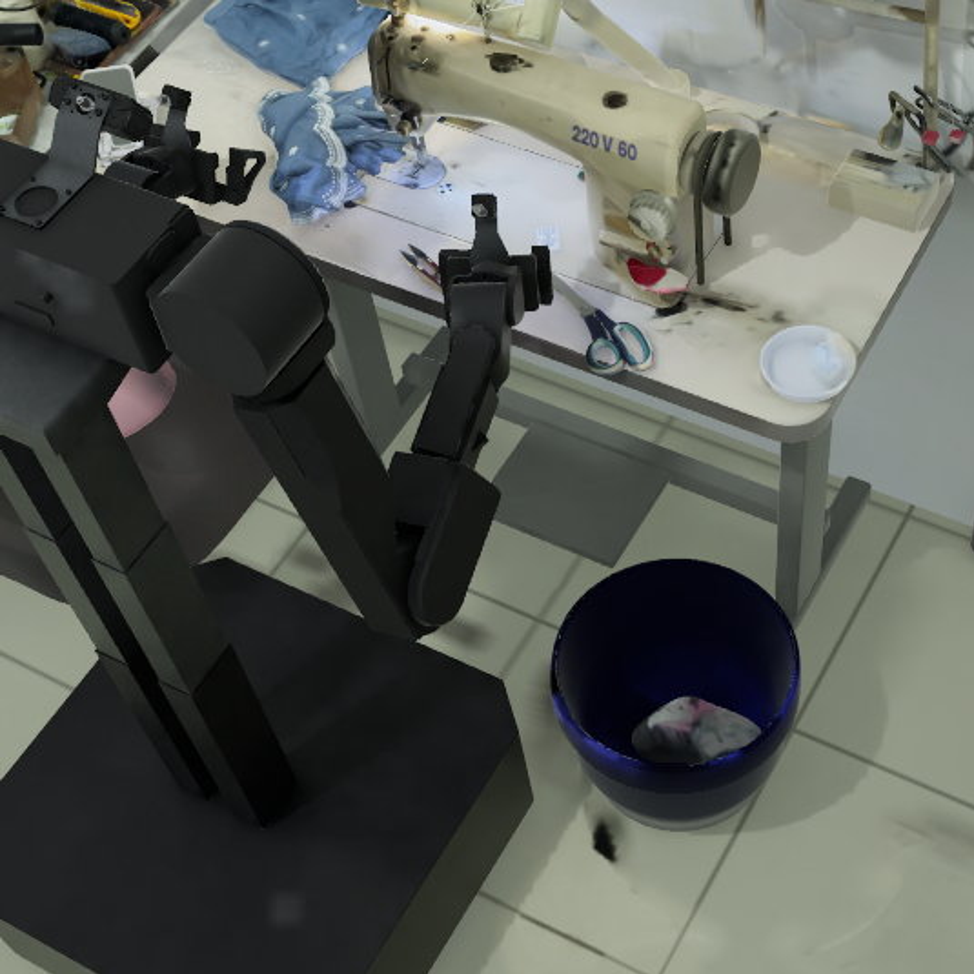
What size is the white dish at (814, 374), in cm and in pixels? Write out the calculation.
True size ≈ 10.9 cm
Opposite edges: (759, 364), (855, 364)
Size in the image = 855 − 759 = 96 px
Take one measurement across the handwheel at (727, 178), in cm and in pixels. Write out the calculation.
True size ≈ 9.6 cm
Opposite edges: (716, 214), (744, 130)
Size in the image = √((744 − 716)² + (214 − 130)²) = 89 px
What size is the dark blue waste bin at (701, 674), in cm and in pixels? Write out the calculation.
True size ≈ 39.0 cm
Opposite edges: (675, 559), (675, 831)
Size in the image = 831 − 559 = 272 px
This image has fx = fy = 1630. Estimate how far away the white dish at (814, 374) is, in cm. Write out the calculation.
Depth = focal length × true size ÷ size in the image = 1630 × 10.9 ÷ 96 = 185.1 cm
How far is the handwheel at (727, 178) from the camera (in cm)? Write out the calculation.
Depth = focal length × true size ÷ size in the image = 1630 × 9.6 ÷ 89 = 175.8 cm
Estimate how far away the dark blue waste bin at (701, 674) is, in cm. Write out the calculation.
Depth = focal length × true size ÷ size in the image = 1630 × 39.0 ÷ 272 = 233.7 cm
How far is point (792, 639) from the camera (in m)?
2.240
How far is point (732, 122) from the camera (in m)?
2.135
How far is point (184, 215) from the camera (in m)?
1.451
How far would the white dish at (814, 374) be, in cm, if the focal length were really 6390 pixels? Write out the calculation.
Depth = focal length × true size ÷ size in the image = 6390 × 10.9 ÷ 96 = 725.5 cm
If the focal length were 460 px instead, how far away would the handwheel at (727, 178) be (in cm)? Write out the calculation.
Depth = focal length × true size ÷ size in the image = 460 × 9.6 ÷ 89 = 49.6 cm
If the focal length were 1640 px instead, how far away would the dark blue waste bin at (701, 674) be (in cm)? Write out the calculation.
Depth = focal length × true size ÷ size in the image = 1640 × 39.0 ÷ 272 = 235.1 cm
